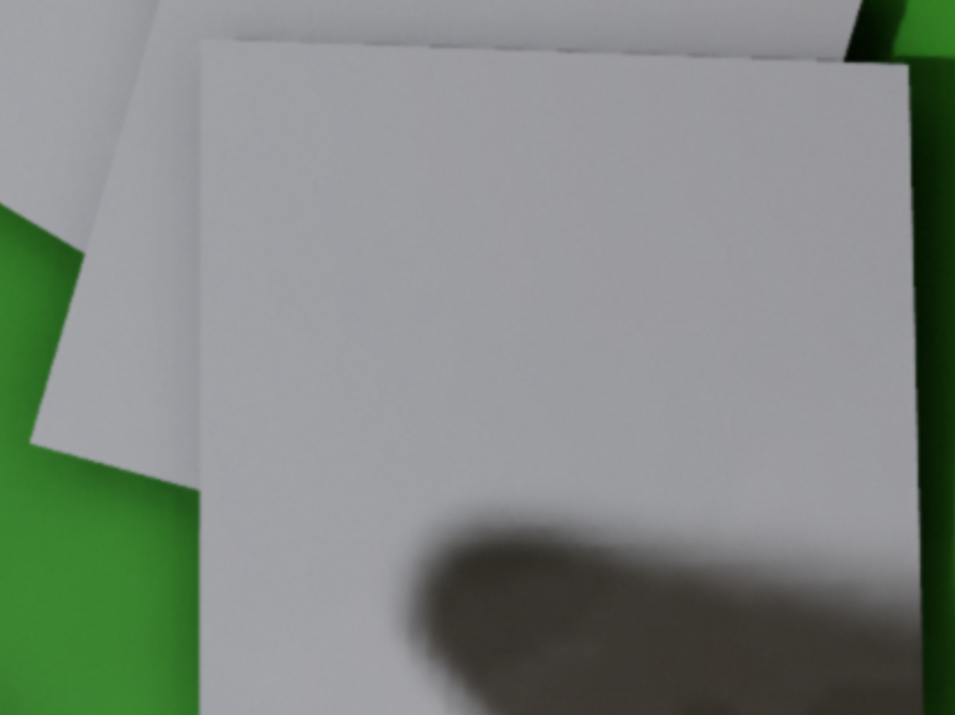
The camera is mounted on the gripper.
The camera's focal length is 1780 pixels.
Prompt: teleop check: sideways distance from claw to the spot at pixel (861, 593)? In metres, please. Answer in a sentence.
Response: The left-right offset of the spot at pixel (861, 593) with respect to the end effector is 0.021 metres right.

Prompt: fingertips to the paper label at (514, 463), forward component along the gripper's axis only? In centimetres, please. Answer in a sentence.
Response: Along where the gripper points, the separation between its tips and the paper label at (514, 463) is 2.8 centimetres.

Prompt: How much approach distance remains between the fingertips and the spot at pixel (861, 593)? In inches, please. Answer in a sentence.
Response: The axial distance from the jaws to the spot at pixel (861, 593) is 0.9 inches.

